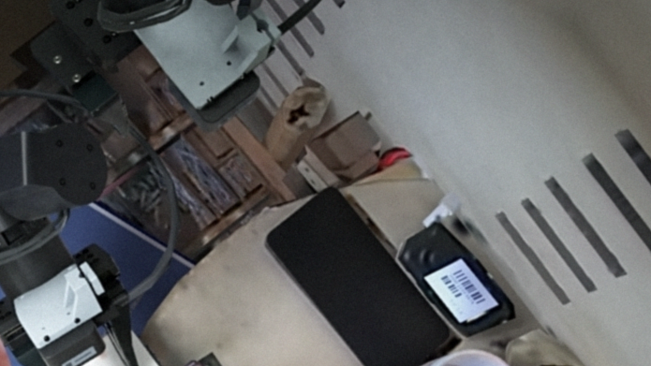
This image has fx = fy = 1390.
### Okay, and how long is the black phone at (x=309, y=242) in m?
Approximately 0.17 meters.

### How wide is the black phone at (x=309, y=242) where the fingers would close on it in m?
Approximately 0.08 meters.

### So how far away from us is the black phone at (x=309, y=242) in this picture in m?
Approximately 1.20 meters.

